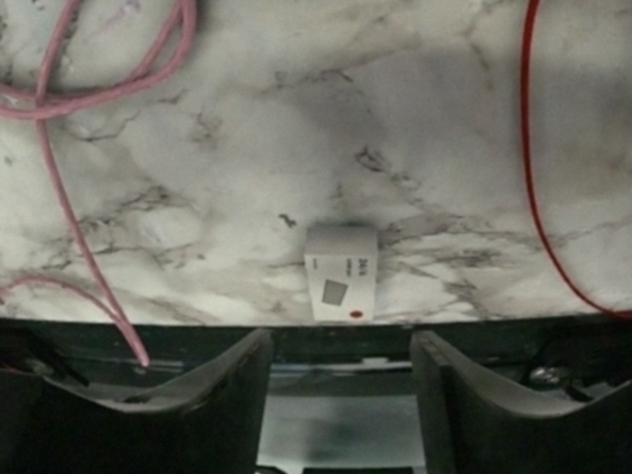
The red headphone cable near <531, 15> lies ahead of the gripper tips, along the gripper axis, by four centimetres.
Compared with the jaws, the red headphone cable near <531, 15> is off to the right.
The side-to-side move that centers the gripper on pixel <311, 65> is one centimetre to the left.
The lateral correction needed for pixel <467, 189> is to the right.
